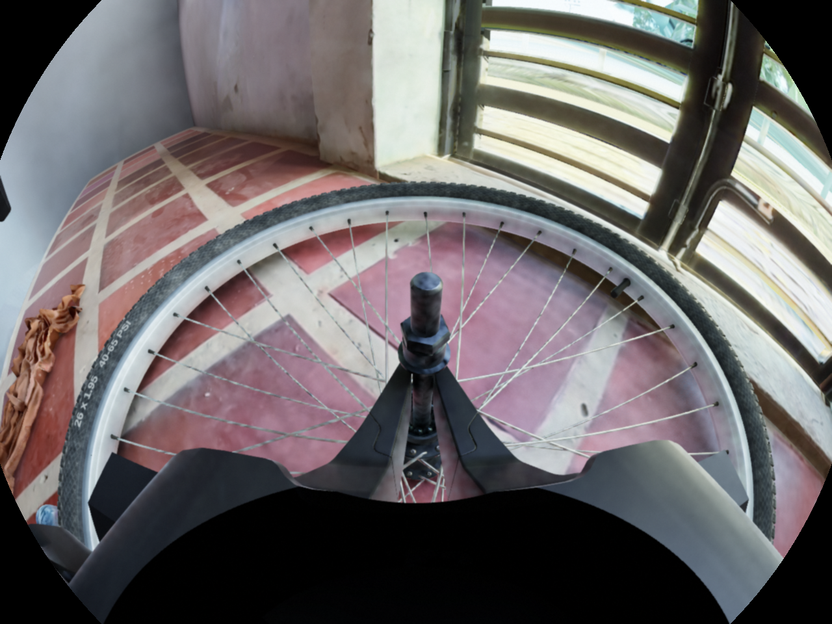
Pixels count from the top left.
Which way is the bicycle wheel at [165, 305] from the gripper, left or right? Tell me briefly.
Left, I think.
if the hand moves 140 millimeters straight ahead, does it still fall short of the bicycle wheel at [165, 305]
no
